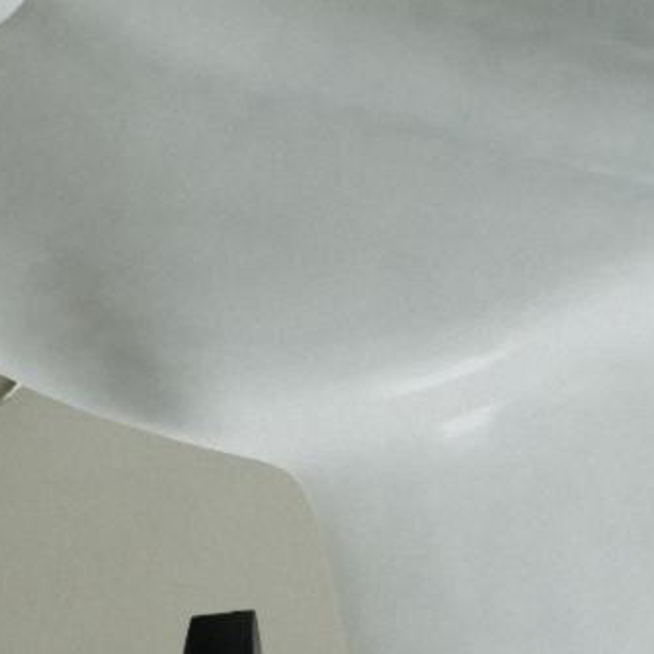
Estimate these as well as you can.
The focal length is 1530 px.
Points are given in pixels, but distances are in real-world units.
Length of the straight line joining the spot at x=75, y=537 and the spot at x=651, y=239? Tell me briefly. Around 895 millimeters, point to point.
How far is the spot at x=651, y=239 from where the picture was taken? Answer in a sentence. Its depth is about 171 millimeters.
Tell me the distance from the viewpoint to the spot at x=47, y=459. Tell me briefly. Approximately 1039 millimeters.
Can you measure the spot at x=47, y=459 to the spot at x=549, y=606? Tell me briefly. Looks like 894 millimeters.
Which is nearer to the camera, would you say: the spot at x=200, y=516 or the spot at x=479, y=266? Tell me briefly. Looks like the spot at x=479, y=266.
